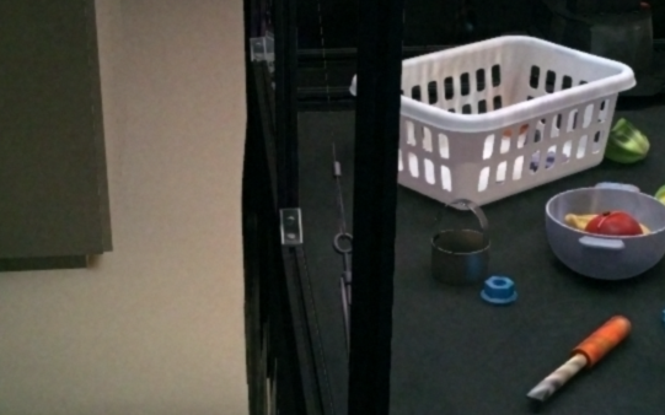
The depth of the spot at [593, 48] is 175cm.
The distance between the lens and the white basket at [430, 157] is 145cm.
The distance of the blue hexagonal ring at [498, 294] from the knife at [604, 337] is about 13cm.
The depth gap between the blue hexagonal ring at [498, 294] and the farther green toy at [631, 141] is 30cm.
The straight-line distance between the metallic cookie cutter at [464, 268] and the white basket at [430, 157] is 20cm.
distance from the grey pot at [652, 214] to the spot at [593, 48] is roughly 45cm
